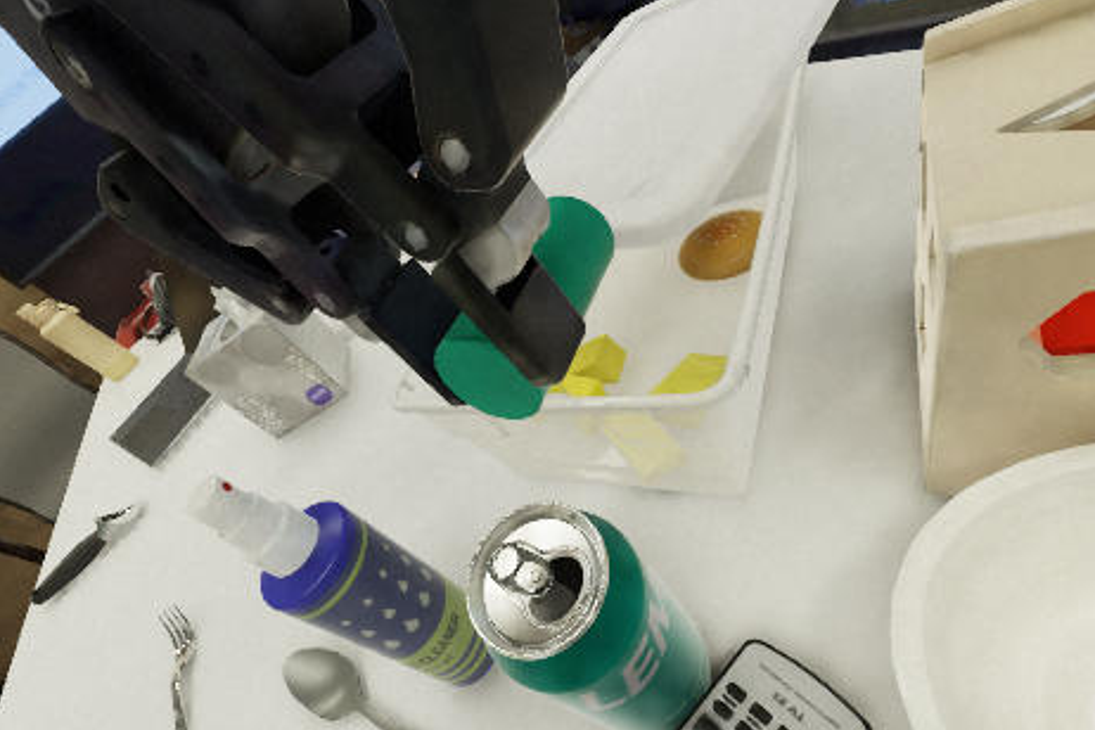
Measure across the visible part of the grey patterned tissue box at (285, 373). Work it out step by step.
Physical size ≈ 17.3 cm
Opposite edges: (198, 346), (348, 393)
Size in the image = √((348 - 198)² + (393 - 346)²) = 157 px
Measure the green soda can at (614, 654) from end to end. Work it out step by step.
Physical size ≈ 11.3 cm
Opposite edges: (490, 530), (682, 722)
Size in the image = √((682 - 490)² + (722 - 530)²) = 272 px
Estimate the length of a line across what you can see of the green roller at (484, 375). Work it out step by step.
Physical size ≈ 3.0 cm
Opposite edges: (443, 340), (532, 417)
Size in the image = √((532 - 443)² + (417 - 340)²) = 118 px
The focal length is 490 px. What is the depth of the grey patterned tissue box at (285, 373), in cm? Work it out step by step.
Depth = focal length · physical size / size in the image = 490 · 17.3 / 157 = 54.0 cm
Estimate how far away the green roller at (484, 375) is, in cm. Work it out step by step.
Depth = focal length · physical size / size in the image = 490 · 3.0 / 118 = 12.5 cm
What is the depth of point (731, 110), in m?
0.263
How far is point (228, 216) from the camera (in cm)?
9.9
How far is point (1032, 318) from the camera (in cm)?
14.3
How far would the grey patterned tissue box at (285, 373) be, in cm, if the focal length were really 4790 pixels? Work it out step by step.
Depth = focal length · physical size / size in the image = 4790 · 17.3 / 157 = 527.8 cm
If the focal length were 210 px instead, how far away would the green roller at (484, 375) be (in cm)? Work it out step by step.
Depth = focal length · physical size / size in the image = 210 · 3.0 / 118 = 5.3 cm
